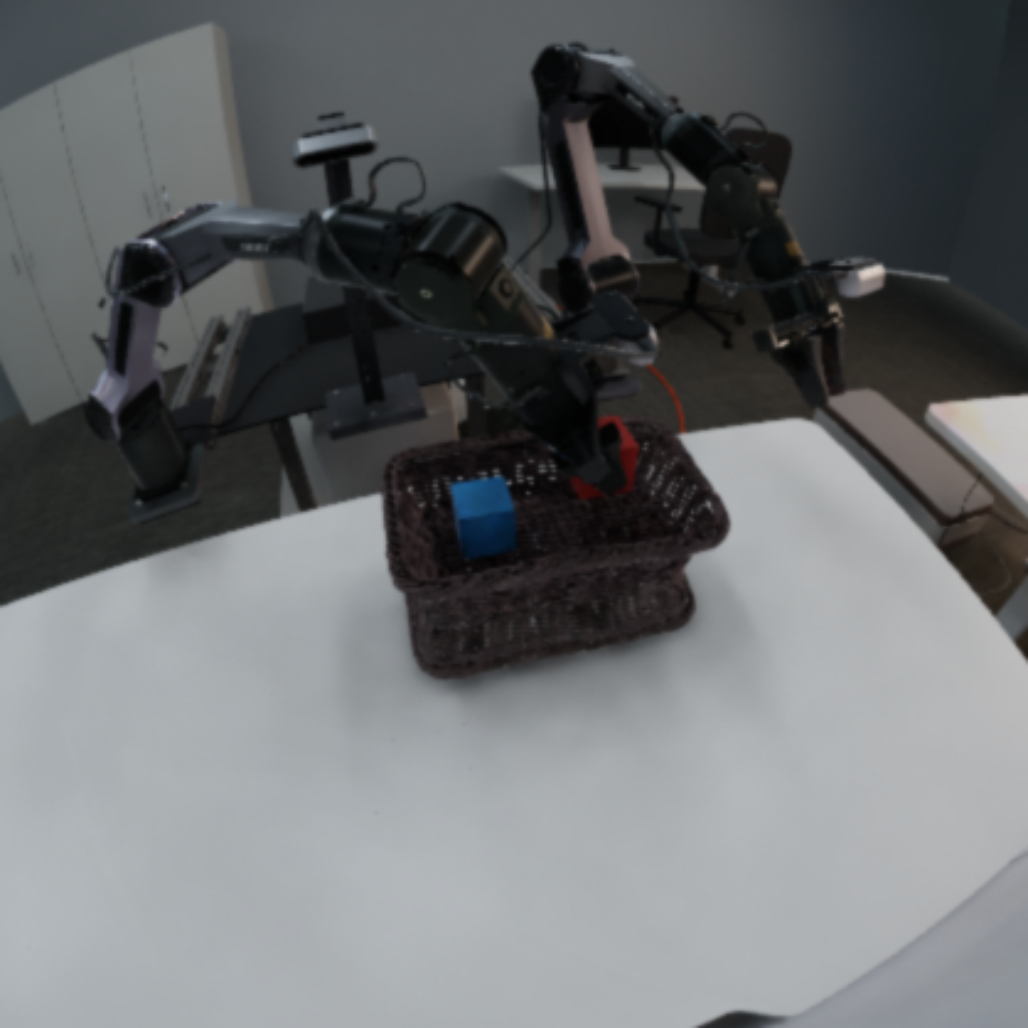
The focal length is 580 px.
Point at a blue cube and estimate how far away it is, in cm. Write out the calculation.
Pixel: (490, 515)
Endpoints: (478, 479), (492, 555)
Span in the image = sqrt((492 - 478)^2 + (555 - 479)^2) = 77 px
True span ≈ 6.9 cm
Depth = focal length * true span / span in the image = 580 * 6.9 / 77 = 52.0 cm
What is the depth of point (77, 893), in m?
0.36
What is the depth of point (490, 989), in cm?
36.4
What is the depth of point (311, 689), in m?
0.53
